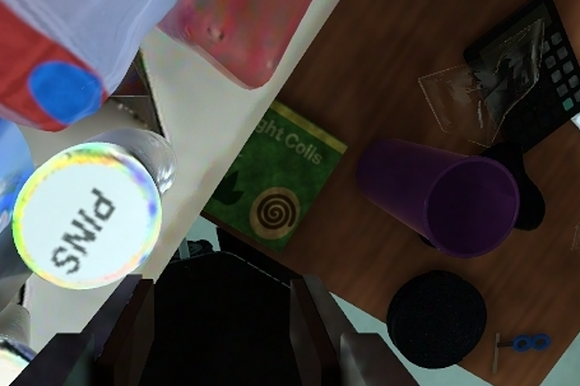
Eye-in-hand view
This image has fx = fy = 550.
How far from the camera would you say the black ridged disc at 444,302 is, in inches? Digits only. Answer: 26
How wide does the black ridged disc at 444,302 measure, in inches? Digits only. Answer: 5
How far into the scene is the purple plastic cup, counting from the camera, in inches? Digits only. Answer: 18
